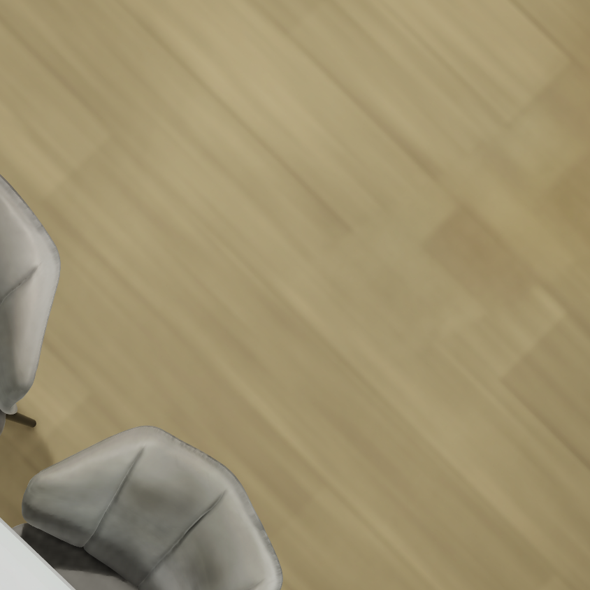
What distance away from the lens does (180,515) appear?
435.4 centimetres

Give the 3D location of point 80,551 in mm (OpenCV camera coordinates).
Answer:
(-364, 435, 4633)

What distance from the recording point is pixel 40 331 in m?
4.369

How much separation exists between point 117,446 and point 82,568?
0.395 m

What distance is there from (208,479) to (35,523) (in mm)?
416

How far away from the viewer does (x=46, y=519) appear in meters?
4.502

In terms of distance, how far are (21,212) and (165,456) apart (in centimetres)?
44.6

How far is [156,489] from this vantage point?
433.4 centimetres

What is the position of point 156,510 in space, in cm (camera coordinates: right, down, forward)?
(-22.0, 34.4, 437.4)

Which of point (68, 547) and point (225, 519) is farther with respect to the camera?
point (68, 547)

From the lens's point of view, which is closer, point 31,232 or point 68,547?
point 31,232

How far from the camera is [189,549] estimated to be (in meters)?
4.401

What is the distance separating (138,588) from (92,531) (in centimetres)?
17.0

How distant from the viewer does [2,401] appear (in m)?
4.535

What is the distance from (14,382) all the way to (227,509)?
43.1cm

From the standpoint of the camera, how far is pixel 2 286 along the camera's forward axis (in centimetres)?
440.5

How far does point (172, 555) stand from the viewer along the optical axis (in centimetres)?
445.7

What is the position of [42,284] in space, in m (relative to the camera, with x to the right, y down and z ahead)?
(-0.399, -0.016, 4.338)

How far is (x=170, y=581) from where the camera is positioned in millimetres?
4500

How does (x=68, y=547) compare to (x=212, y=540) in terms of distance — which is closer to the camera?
(x=212, y=540)

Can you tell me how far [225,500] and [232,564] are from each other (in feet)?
0.357
